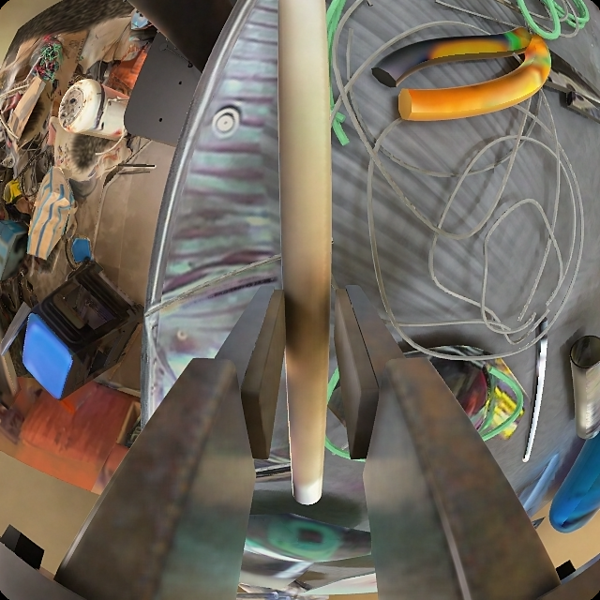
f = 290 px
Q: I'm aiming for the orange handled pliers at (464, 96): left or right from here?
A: right
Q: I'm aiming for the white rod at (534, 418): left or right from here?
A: right
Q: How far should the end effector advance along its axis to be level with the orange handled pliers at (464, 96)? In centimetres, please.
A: 4.6
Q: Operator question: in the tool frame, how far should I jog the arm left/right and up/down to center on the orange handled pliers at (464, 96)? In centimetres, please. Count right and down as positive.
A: (7.3, -9.1)
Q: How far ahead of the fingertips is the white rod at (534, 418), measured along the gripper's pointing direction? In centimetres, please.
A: 6.1
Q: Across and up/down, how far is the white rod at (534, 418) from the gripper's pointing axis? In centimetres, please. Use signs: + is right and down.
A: (21.5, 13.6)
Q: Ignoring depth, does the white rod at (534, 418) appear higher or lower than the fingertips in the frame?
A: lower
